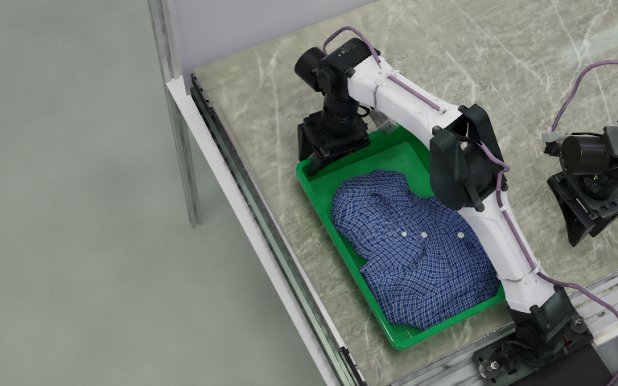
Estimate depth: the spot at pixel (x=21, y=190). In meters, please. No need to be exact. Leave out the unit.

2.3

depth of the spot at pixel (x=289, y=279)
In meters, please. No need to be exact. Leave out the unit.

1.4

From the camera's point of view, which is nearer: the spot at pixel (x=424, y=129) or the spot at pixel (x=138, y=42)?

spot at pixel (x=424, y=129)

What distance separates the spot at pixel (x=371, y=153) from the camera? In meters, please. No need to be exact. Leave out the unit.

1.5

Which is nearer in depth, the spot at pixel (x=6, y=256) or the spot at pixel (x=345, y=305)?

spot at pixel (x=345, y=305)

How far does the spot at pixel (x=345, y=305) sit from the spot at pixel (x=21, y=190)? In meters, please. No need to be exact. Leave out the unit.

1.3

